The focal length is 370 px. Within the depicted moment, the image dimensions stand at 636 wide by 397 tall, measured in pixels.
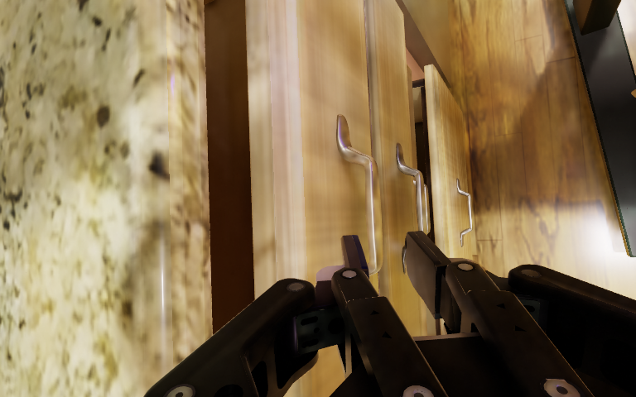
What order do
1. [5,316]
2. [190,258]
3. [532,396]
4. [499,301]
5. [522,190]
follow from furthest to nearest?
[522,190]
[5,316]
[190,258]
[499,301]
[532,396]

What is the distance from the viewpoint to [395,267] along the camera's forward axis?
1.077ft

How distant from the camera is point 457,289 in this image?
0.11m

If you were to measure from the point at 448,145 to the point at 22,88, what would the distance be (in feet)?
1.90

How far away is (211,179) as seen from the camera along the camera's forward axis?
13.77 inches

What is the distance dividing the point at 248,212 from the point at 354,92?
0.14m

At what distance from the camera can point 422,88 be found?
611mm

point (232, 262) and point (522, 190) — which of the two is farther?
point (522, 190)

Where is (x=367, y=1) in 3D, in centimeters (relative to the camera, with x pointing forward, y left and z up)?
(32.0, -4.3, 17.3)

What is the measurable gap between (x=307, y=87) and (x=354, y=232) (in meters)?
0.10

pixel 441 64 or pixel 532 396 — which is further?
pixel 441 64

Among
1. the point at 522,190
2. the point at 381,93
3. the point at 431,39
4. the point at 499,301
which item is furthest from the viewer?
the point at 522,190

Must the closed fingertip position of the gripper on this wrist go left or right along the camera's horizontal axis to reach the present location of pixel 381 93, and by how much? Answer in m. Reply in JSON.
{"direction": "right", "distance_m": 0.027}

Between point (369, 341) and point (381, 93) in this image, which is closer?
point (369, 341)

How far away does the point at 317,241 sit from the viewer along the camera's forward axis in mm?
197

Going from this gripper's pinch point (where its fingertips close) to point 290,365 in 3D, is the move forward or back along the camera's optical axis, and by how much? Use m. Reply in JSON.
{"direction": "back", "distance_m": 0.054}

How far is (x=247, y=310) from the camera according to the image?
10.2 centimetres

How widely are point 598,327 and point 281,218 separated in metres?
0.12

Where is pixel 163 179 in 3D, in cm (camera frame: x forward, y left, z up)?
(13.3, 5.6, 0.7)

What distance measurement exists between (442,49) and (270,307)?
0.79 meters

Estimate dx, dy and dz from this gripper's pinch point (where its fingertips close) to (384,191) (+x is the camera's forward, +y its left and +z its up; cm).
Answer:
(15.0, -2.9, 3.1)

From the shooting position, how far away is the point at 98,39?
0.15 metres

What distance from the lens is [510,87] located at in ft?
2.87

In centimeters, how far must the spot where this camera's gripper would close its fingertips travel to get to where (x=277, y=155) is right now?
6.7

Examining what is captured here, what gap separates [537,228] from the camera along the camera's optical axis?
837mm

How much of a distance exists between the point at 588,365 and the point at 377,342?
2.61 inches

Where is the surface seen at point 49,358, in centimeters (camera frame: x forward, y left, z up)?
(16.0, 11.8, -7.0)
